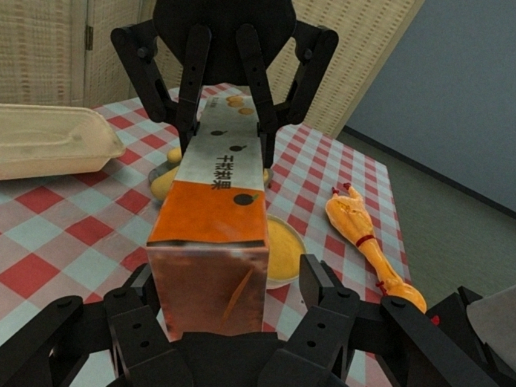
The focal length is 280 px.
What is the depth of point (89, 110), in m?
0.468
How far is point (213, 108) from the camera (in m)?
0.255
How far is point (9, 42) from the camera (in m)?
0.500
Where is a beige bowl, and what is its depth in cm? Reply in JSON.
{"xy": [295, 233], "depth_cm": 41.3}
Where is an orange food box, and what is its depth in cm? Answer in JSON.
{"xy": [221, 236], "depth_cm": 11.5}
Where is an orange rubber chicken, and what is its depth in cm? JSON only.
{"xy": [361, 224], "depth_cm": 50.6}
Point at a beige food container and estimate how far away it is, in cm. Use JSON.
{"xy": [64, 134], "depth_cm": 47.8}
